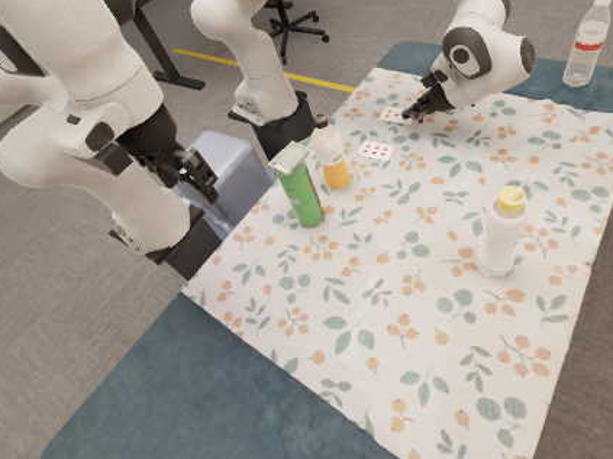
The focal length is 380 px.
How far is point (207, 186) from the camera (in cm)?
50.9
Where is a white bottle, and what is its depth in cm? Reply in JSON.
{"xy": [499, 235], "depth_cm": 61.0}
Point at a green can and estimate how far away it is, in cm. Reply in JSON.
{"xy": [296, 194], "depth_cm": 78.5}
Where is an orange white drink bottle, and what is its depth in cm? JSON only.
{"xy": [338, 175], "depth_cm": 89.4}
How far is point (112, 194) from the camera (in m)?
0.780
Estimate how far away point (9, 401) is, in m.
1.606
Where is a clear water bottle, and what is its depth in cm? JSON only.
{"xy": [581, 58], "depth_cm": 91.5}
